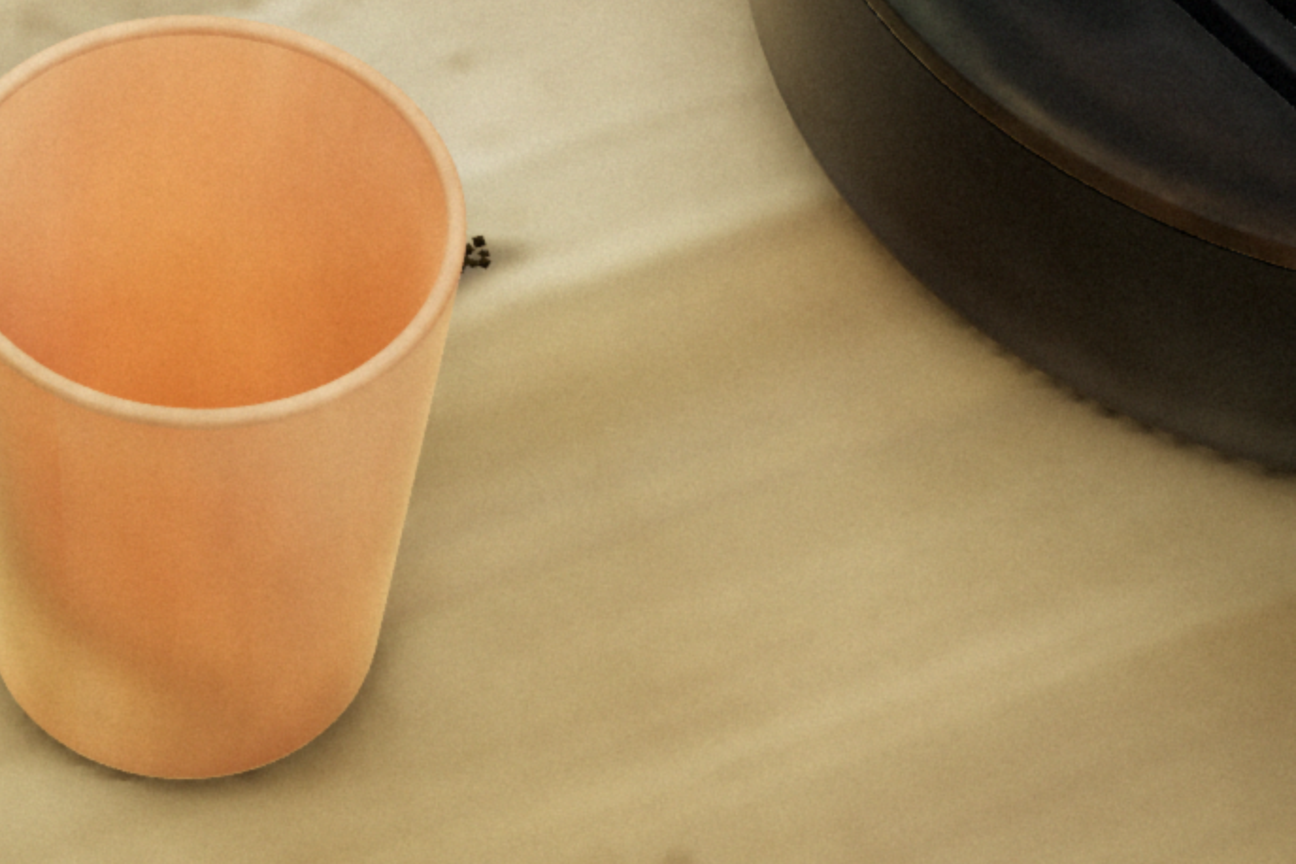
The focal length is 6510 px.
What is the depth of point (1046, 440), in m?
0.55
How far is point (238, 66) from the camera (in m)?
0.51
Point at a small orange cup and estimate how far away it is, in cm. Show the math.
Pixel: (263, 221)
Edges: (167, 17), (277, 759)
Apparent size = sqrt((277 - 167)^2 + (759 - 17)^2) = 750 px
Physical size ≈ 6.2 cm
Distance from the camera = focal length * physical size / apparent size = 6510 * 6.2 / 750 = 53.8 cm
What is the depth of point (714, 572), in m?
0.54
